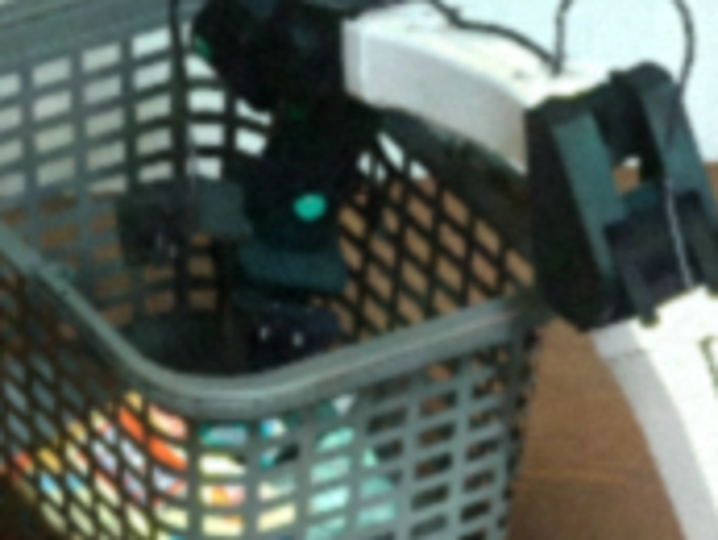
Quick one: depth of pixel [338, 64]? Reply in plain English.
Answer:
The depth of pixel [338, 64] is 4.09 metres.
the depth at pixel [458, 172]? Reply in plain English.
Answer:
In camera coordinates, pixel [458, 172] has a depth of 4.20 metres.
How far do you reckon pixel [388, 517] is from pixel [454, 413]? Reply in plain English.
Answer:
Straight-line distance, pixel [388, 517] to pixel [454, 413]: 0.19 metres.
Need depth of pixel [454, 413] from the camera. Reply in plain English.
Answer:
The depth of pixel [454, 413] is 4.09 metres.
From pixel [558, 118], how far is pixel [2, 22]? Reply in plain English.
Answer:
Pixel [558, 118] and pixel [2, 22] are 0.49 metres apart.
From where this photo was taken, how far away is pixel [388, 517]? Reply in plain English.
Answer:
In camera coordinates, pixel [388, 517] has a depth of 4.27 metres.
i need the depth for pixel [699, 201]
Reply in plain English.
Answer:
The estimated depth of pixel [699, 201] from the camera is 3.98 metres.
